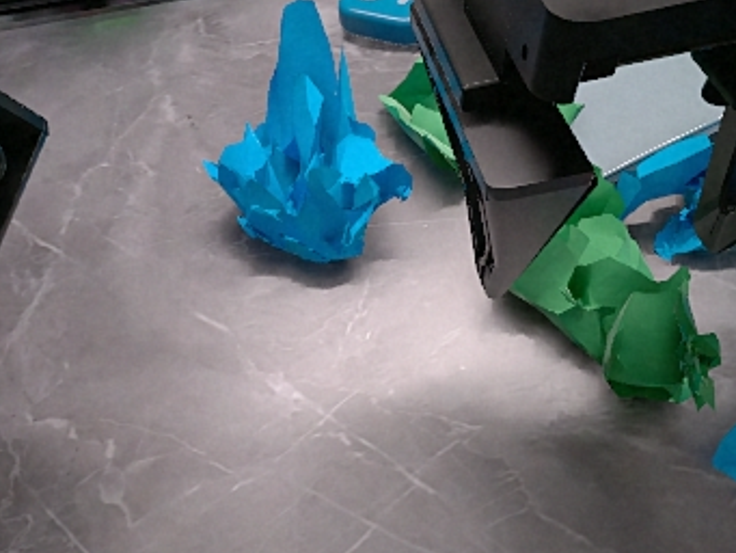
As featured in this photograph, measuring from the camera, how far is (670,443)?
18.2 cm

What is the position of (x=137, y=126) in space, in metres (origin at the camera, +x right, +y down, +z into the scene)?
(-0.130, -0.076, 0.313)

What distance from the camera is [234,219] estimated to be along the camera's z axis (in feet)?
0.86

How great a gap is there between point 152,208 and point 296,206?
0.08m

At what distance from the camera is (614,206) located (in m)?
0.23

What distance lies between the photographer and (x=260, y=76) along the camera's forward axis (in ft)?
1.08

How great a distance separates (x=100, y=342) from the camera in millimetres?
225

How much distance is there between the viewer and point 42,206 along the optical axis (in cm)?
28.1

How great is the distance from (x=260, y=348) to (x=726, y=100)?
165 millimetres

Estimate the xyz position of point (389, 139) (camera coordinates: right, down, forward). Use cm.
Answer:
(0.8, -6.1, 28.8)

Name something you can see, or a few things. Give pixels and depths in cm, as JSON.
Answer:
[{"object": "green paper scrap", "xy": [607, 264], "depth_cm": 19.8}, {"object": "blue paper scrap", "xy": [290, 158], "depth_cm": 26.3}]

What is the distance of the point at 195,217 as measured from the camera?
0.874ft

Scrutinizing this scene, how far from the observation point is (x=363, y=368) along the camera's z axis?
20.8 cm
